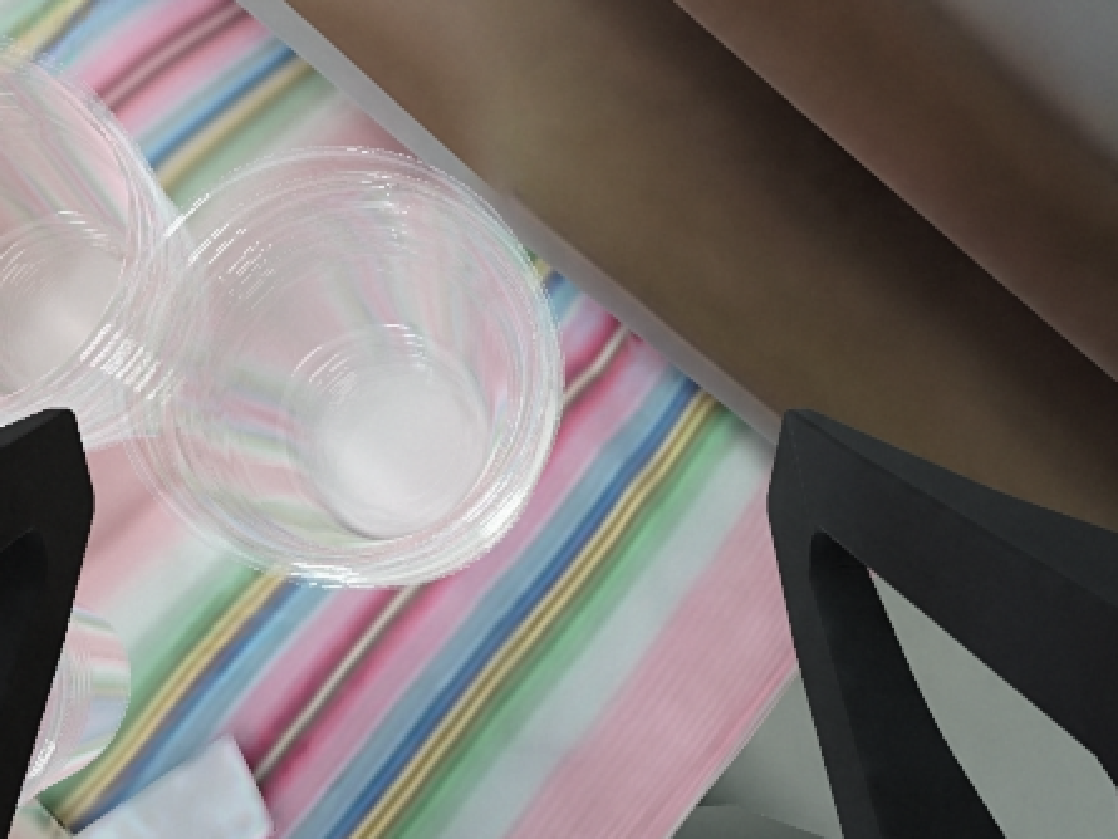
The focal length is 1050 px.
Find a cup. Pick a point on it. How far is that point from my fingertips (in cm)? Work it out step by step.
Where the fingertips would meet: at (430, 455), depth ≈ 12.0 cm
Cup: at (448, 332), depth ≈ 22.3 cm
Forward = object depth - fingertip depth = 22.3 - 12.0 = 10.3 cm
Right of the fingertips ≈ 0.1 cm
Down from the fingertips ≈ -2.0 cm
Total distance = √(forward² + right² + down²) = √(10.3² + 0.1² + (-2.0)²) = 10.5 cm
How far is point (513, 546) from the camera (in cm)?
30.4
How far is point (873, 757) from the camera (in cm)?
9.7
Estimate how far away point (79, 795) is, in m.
0.278
